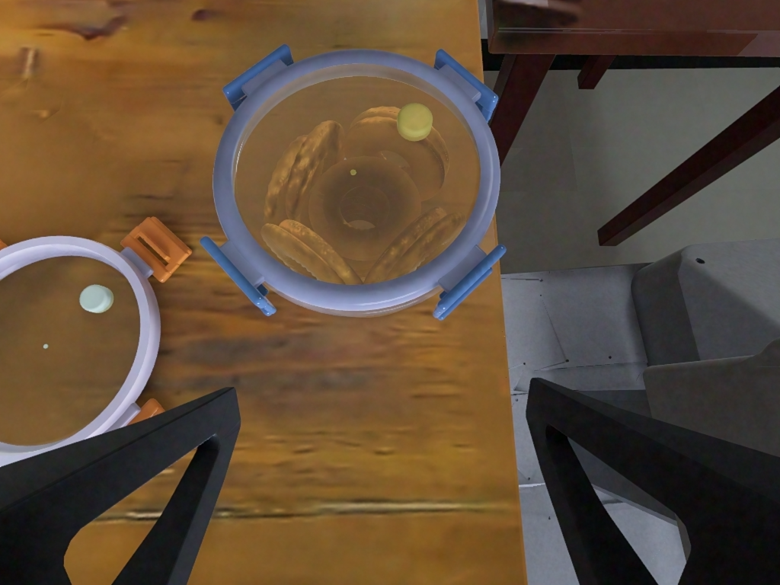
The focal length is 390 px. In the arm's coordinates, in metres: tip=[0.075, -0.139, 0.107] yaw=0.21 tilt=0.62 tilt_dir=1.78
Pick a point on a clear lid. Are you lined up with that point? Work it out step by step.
Clear lid: pixel (315, 158)
Spot straight below the gripper: (385, 397)
Error right in the image ≈ -0.029 m
Error up in the image ≈ 0.097 m
Image right, in the arm's axes = (cos(yaw), sin(yaw)) = (cos(0.21), sin(0.21)) = (0.978, 0.208)
Image up, in the arm's axes = (-sin(yaw), cos(yaw)) = (-0.208, 0.978)
Move = error right * image right + error up * image up = -0.029 * (0.978, 0.208) + 0.097 * (-0.208, 0.978) = (-0.049, 0.089) m
Goal = tip + move = (0.075, -0.139) + (-0.049, 0.089) = (0.026, -0.050) m
Distance to move = sqrt((-0.049)^2 + 0.089^2) = 0.102 m
Lined up (within 0.02 m)? 0.102 >= 0.02, so no
